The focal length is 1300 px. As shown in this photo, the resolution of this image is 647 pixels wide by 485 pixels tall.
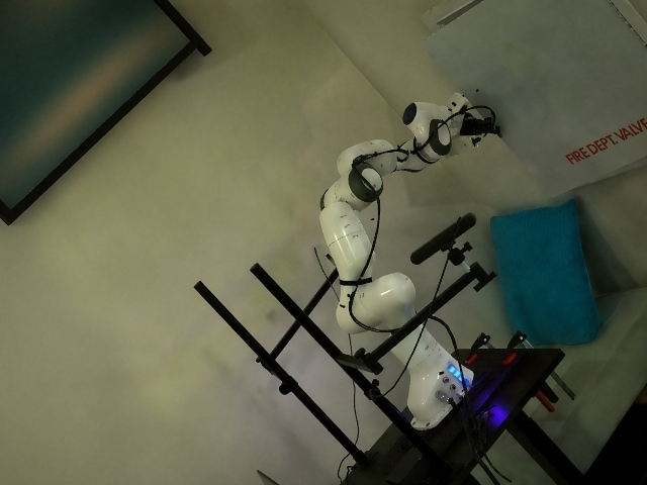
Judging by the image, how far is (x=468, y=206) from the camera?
15.331 feet

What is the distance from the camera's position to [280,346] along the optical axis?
3932 mm

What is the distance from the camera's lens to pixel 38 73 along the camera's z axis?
400.6 centimetres

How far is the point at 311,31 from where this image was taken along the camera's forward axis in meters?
4.50

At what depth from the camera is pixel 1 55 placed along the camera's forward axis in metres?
3.96

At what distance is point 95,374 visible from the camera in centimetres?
394.5

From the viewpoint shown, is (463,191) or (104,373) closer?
(104,373)

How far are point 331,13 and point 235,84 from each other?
0.42 metres

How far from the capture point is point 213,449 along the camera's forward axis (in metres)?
4.08

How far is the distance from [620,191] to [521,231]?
1.429ft

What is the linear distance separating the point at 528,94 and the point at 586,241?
720 millimetres

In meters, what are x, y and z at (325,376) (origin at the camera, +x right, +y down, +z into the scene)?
(0.005, 0.441, 4.296)

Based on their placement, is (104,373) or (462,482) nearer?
(462,482)

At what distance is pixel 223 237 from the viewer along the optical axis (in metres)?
4.22

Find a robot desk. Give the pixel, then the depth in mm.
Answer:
(446, 456), 3399 mm

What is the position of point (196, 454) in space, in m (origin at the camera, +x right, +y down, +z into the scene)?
(-0.394, 0.657, 4.048)

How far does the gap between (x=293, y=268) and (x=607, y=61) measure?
1.24 metres

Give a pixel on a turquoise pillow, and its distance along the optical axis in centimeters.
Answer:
(528,269), 442.9 centimeters

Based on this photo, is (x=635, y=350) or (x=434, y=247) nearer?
(x=434, y=247)
